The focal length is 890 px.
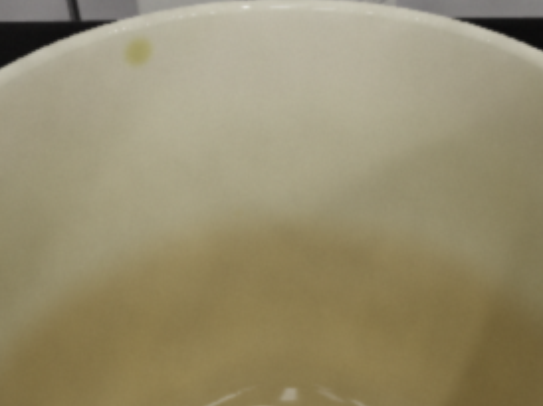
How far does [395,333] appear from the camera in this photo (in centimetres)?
15.6

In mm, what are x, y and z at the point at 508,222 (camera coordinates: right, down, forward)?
(33, 3, 125)

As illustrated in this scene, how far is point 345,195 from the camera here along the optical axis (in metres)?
0.141

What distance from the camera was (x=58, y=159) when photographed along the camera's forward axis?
4.68 inches

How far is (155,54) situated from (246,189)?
0.031 meters

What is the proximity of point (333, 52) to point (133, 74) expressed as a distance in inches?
1.08

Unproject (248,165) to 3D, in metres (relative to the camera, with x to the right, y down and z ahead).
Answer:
(-0.004, -0.006, 0.138)

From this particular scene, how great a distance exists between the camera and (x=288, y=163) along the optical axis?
13.8cm

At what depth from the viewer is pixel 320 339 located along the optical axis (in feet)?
0.534

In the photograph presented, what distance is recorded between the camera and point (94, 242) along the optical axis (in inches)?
5.29

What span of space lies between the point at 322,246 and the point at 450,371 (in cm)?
3.1

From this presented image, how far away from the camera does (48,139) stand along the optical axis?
115 millimetres

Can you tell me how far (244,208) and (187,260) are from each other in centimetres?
1.4

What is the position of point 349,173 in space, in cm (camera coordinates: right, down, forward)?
(1.2, -0.5, 13.7)

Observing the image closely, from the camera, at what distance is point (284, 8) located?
0.387 ft

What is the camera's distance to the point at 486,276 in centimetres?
13.5

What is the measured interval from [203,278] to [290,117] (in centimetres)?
3.6
